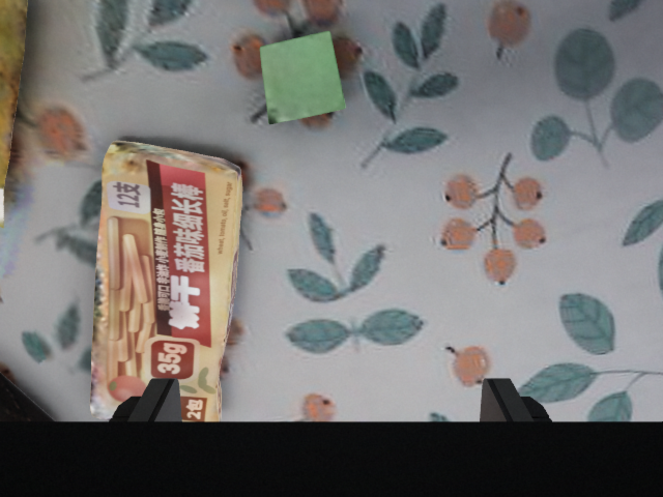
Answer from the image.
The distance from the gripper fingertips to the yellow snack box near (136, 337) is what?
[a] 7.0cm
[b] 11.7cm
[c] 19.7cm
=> c
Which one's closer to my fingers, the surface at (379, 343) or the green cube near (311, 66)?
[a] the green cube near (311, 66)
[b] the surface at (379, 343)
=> a
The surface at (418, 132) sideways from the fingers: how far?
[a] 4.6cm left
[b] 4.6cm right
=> b
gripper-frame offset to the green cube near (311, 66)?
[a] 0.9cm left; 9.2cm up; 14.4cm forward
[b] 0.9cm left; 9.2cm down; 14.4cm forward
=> a
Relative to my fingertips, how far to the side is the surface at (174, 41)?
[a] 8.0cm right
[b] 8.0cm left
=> b
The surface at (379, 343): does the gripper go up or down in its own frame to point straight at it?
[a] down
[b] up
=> a
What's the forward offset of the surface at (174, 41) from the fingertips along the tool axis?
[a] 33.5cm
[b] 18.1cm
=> b
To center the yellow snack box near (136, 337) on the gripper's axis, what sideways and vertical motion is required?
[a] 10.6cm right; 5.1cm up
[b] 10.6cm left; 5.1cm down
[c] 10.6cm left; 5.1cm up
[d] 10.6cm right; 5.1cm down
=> b
